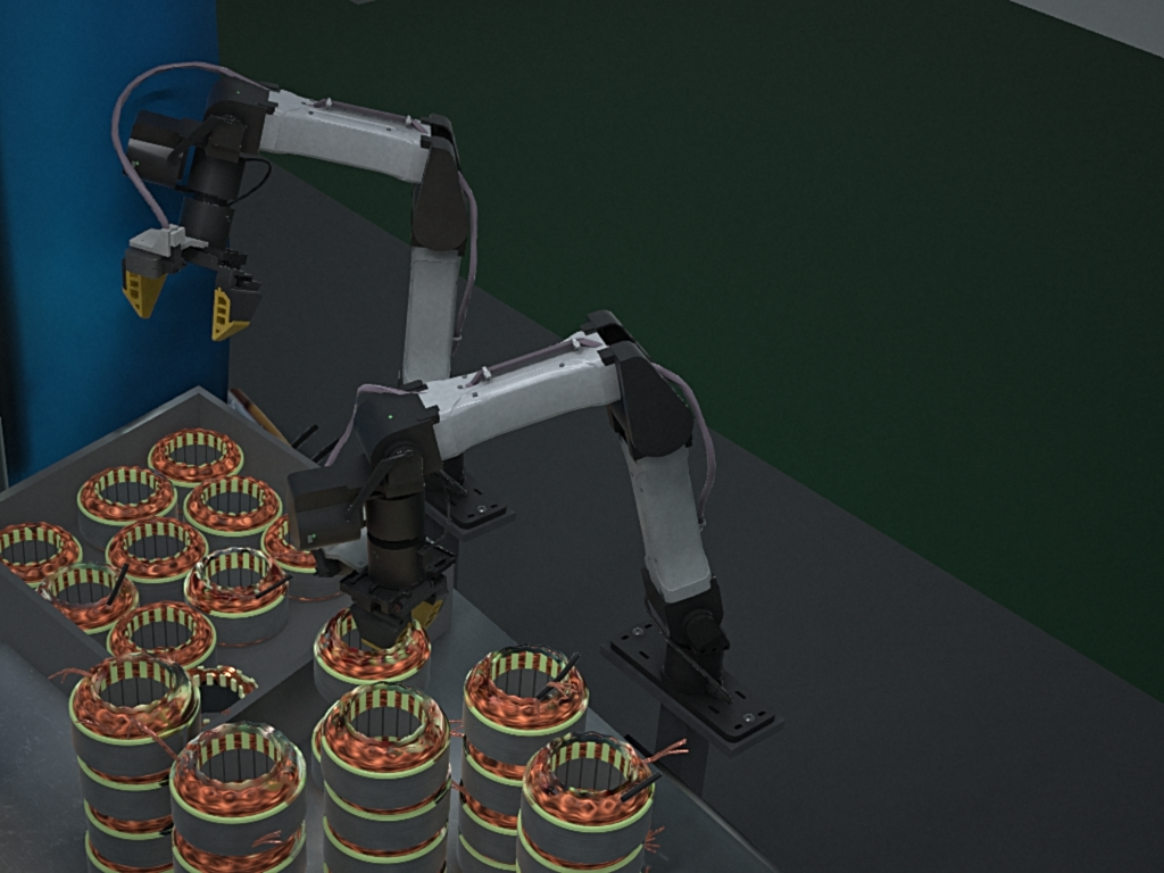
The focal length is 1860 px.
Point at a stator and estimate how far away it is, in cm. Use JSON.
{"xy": [581, 832], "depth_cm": 153.9}
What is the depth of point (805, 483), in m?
3.65
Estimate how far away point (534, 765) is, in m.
1.58
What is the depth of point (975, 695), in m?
3.15
